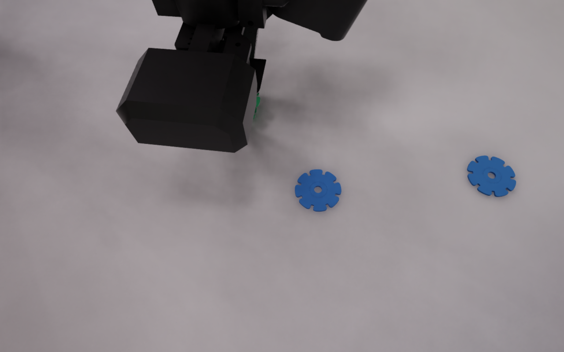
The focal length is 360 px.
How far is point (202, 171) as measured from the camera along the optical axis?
0.270 meters

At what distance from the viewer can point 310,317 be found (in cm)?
21.9

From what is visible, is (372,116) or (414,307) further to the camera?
(372,116)

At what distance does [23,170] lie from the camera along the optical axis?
0.276m

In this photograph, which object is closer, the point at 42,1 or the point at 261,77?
the point at 261,77

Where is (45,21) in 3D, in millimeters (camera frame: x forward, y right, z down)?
(358, -237, -155)

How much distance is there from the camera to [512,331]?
211 mm

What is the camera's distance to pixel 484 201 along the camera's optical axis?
250mm

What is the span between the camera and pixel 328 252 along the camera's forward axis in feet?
0.779

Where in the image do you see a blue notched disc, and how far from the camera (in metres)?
(312, 180), 0.260 metres

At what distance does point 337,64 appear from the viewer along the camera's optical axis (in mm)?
316

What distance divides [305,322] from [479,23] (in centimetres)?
31.0

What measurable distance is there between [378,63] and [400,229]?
15.3cm

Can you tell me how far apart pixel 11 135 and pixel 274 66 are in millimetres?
226

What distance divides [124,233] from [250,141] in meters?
0.114

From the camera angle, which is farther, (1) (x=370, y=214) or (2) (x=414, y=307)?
(1) (x=370, y=214)

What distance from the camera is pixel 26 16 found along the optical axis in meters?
0.363

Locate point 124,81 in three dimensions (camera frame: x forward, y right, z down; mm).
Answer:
(316, -139, -84)
